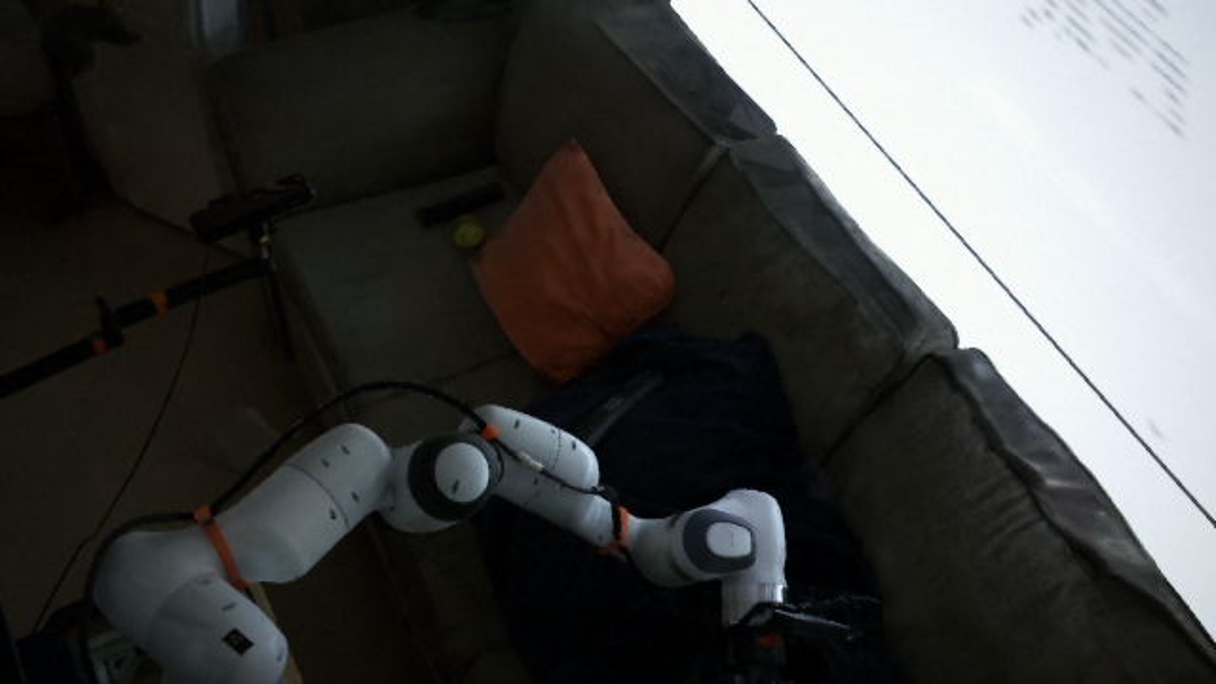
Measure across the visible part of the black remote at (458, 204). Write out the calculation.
Real size ~ 18.7 cm
Edge pixels: (418, 219), (503, 189)
Size in pixels = sqrt((503 - 418)**2 + (219 - 189)**2) = 90 px
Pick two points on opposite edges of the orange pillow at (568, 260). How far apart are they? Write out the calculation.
Real size ~ 29.4 cm
Edge pixels: (495, 316), (624, 219)
Size in pixels = sqrt((624 - 495)**2 + (316 - 219)**2) = 161 px
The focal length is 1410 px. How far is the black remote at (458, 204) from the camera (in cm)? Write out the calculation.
Depth = focal length * real size / size in pixels = 1410 * 18.7 / 90 = 293.0 cm
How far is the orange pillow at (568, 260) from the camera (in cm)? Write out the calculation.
Depth = focal length * real size / size in pixels = 1410 * 29.4 / 161 = 257.5 cm
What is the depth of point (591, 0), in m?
2.696
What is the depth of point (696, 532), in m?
1.835
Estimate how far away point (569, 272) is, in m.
2.487
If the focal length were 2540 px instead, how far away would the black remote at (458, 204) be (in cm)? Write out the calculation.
Depth = focal length * real size / size in pixels = 2540 * 18.7 / 90 = 527.8 cm
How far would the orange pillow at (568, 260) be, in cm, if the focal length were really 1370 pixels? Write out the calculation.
Depth = focal length * real size / size in pixels = 1370 * 29.4 / 161 = 250.2 cm
